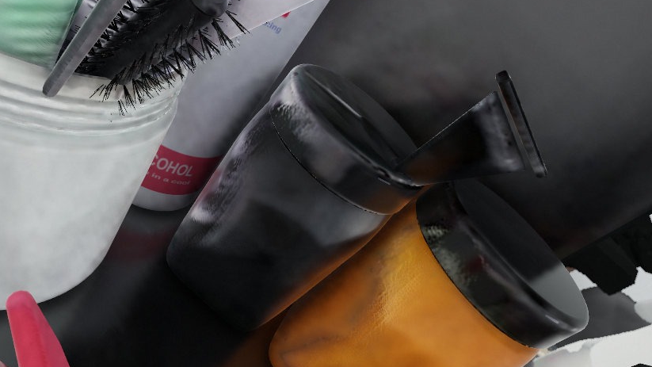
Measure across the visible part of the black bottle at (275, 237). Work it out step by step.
Physical size ≈ 8.2 cm
Opposite edges: (210, 178), (322, 279)
Size in the image = √((322 - 210)² + (279 - 178)²) = 151 px
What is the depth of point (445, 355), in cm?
17.6
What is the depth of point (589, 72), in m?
0.212
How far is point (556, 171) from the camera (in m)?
0.234
